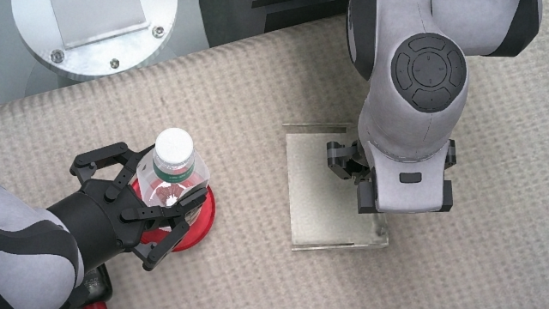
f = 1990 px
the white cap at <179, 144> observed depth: 1.93 m
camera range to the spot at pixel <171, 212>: 2.00 m
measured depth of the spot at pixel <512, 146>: 2.19 m
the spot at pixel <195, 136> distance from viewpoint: 2.17 m
